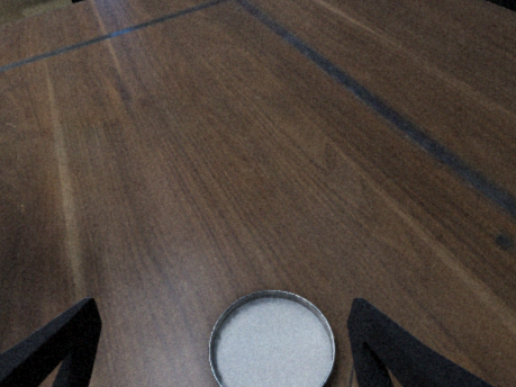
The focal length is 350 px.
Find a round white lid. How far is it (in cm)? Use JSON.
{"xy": [258, 367], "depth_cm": 23.9}
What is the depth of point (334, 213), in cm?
31.3
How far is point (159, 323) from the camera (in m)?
0.273
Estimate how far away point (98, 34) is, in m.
0.619
